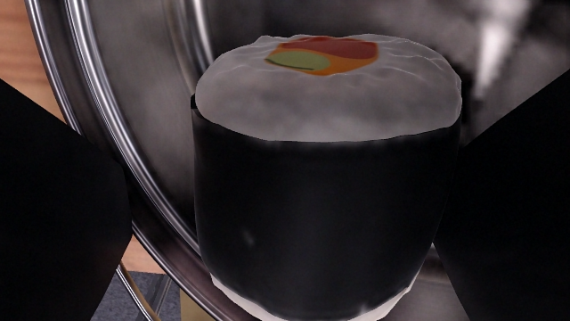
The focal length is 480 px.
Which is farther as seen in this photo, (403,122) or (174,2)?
(174,2)

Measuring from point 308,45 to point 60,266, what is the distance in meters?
0.039

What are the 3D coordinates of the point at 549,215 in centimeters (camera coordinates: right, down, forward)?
(2.3, 0.5, 4.1)

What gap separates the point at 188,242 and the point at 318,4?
0.042m

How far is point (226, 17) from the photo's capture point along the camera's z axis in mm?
81

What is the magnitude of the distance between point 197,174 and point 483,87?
1.65 inches

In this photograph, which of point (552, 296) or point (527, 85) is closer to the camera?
point (552, 296)

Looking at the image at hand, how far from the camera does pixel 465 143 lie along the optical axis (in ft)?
0.237

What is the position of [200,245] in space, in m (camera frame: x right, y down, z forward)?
(-0.011, 0.012, 0.065)

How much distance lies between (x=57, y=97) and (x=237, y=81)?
0.098 feet

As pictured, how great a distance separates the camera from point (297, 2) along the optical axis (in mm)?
74

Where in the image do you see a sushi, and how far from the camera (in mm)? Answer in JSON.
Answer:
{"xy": [284, 165], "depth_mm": 50}

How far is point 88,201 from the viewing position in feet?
0.183

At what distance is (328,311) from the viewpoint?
0.055 meters

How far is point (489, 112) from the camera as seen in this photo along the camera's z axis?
2.72 inches

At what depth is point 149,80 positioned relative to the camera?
77 mm

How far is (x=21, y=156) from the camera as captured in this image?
0.140 feet
